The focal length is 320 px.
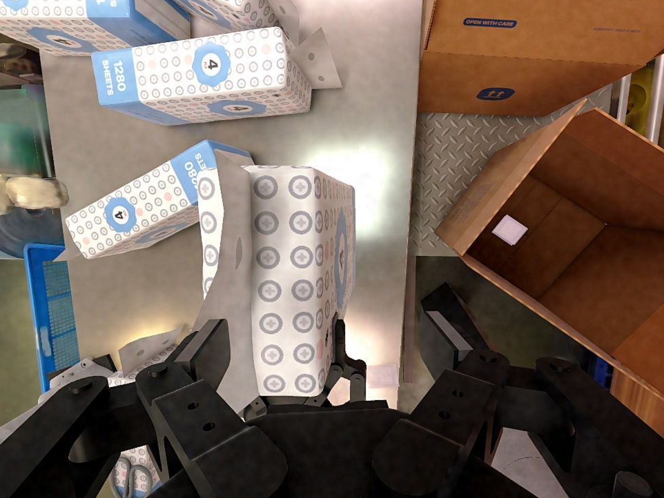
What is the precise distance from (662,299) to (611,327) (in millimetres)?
93

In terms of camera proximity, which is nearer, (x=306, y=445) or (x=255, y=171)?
(x=306, y=445)

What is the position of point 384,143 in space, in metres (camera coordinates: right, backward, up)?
(0.100, -0.611, 0.198)

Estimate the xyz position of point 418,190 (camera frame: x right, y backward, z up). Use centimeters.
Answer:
(24.6, -91.7, 16.5)

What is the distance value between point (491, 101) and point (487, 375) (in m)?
0.818

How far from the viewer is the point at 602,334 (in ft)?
2.032

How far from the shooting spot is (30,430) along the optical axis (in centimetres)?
7.4

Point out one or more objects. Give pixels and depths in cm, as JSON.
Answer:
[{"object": "silver cylinder", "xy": [656, 85], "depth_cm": 78.1}, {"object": "blue plastic crate", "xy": [39, 300], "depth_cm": 123.1}, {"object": "brown cardboard carton", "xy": [614, 299], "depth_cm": 64.9}, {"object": "small translucent packet", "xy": [375, 375], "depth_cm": 68.5}]

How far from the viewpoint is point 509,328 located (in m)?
1.392

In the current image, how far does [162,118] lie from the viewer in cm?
61.1

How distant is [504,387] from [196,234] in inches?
27.98

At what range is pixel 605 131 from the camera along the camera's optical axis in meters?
0.452

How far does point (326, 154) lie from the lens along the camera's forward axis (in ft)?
2.077

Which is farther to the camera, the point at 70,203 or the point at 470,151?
the point at 470,151

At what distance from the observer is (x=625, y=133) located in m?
0.425

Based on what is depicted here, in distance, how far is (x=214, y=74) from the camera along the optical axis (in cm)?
48.8

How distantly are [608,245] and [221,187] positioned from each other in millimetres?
950

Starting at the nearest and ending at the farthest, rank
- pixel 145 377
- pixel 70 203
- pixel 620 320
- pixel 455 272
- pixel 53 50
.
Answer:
pixel 145 377
pixel 620 320
pixel 53 50
pixel 70 203
pixel 455 272
